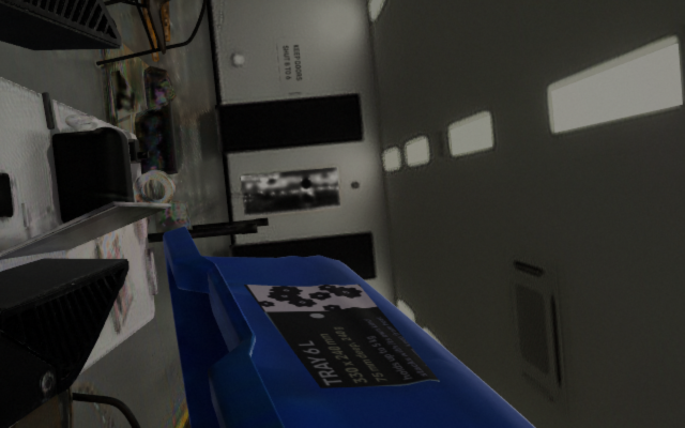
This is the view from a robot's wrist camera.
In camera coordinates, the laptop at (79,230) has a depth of 112.6 cm.
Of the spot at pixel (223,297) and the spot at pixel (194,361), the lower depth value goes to the spot at pixel (223,297).
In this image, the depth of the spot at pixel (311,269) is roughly 27.7 cm.
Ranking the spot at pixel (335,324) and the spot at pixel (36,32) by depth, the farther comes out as the spot at pixel (335,324).
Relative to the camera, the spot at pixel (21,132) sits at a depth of 121.7 cm.
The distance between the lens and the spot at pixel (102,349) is 156.0 cm.
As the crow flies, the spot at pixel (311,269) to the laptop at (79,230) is 95.8 cm.
